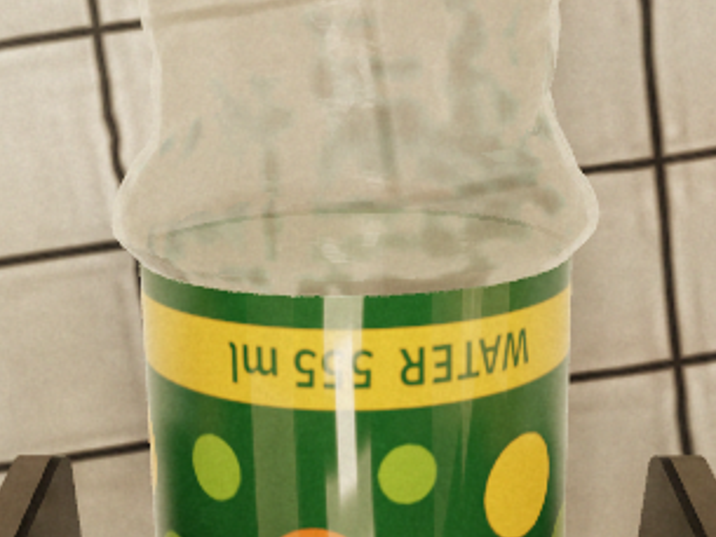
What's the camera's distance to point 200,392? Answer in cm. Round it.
13cm
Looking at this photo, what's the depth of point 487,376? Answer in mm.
123mm
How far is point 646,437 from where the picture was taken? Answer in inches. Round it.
7in
